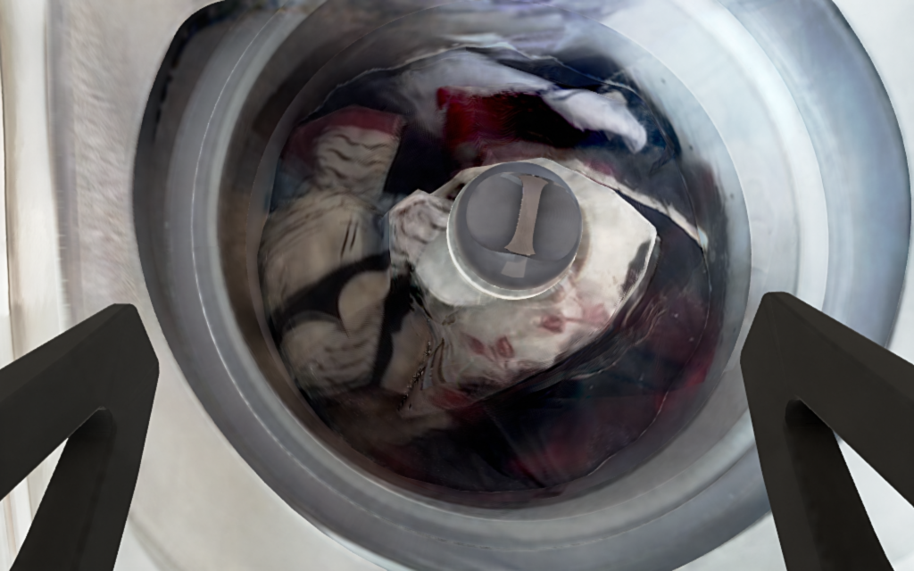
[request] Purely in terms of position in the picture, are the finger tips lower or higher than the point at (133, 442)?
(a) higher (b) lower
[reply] (a) higher
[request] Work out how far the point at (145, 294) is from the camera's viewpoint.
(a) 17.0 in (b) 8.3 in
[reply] (a) 17.0 in
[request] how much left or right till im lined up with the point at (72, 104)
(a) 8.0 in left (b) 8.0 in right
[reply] (a) 8.0 in left
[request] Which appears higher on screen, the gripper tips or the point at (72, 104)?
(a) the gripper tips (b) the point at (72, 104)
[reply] (b) the point at (72, 104)
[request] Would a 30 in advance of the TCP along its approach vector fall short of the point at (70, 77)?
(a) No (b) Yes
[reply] (a) No
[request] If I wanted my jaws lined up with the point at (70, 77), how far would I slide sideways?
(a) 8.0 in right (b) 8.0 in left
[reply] (b) 8.0 in left
